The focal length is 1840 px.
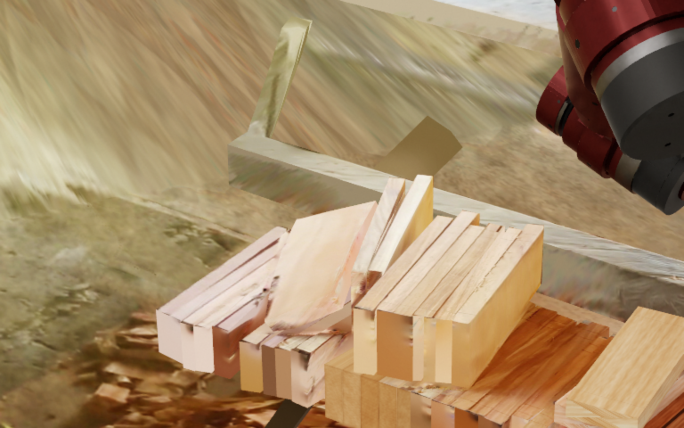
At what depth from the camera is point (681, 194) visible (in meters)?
1.562

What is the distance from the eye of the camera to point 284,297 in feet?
6.794

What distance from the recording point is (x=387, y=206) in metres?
2.144

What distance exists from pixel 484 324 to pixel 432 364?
7.1 centimetres

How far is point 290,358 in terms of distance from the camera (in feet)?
6.641

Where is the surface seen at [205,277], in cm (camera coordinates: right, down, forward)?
(-16.2, 7.5, 217.8)

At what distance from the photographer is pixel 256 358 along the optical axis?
6.697 feet

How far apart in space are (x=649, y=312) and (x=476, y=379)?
19.6 centimetres

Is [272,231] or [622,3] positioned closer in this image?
[622,3]

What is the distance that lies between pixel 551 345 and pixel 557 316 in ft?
0.231

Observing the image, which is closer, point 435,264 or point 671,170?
point 671,170

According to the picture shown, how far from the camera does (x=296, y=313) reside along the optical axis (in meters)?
2.036

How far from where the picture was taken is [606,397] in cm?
179.9

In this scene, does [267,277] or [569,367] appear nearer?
[569,367]

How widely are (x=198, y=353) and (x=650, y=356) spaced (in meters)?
0.529

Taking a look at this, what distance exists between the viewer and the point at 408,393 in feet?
6.350

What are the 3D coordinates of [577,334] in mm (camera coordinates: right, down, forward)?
(260, 133, 2031)

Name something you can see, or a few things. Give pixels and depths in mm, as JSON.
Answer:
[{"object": "light wooden block", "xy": [652, 366], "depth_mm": 1847}, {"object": "orange-brown wooden block", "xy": [488, 393], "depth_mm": 1923}]
